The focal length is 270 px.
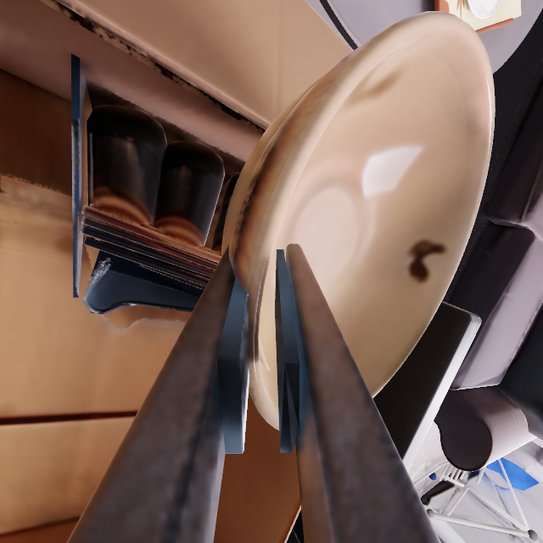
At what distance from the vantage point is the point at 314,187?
10.1 centimetres

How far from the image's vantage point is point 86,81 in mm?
194

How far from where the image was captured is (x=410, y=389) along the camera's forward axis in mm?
570

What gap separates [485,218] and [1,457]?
1.533 m

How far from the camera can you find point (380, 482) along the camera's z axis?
0.023 metres

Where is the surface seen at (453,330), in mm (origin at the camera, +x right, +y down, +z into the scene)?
(349, 113, 526)

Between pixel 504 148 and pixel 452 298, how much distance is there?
0.650 meters

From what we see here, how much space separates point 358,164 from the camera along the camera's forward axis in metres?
0.109

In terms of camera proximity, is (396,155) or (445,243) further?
(445,243)

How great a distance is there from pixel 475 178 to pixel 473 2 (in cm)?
58.7

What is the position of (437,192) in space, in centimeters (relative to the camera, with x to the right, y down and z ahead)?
(7.7, -3.7, 12.7)

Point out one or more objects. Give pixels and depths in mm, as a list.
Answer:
- dark utensil holder (136,156): 190 mm

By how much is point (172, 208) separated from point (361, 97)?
0.183 meters

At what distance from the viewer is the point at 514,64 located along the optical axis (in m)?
1.154

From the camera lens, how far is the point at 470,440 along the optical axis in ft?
3.401

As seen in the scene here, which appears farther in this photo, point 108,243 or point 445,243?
point 108,243

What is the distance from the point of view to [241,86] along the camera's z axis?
152 millimetres

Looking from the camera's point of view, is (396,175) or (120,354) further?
(120,354)
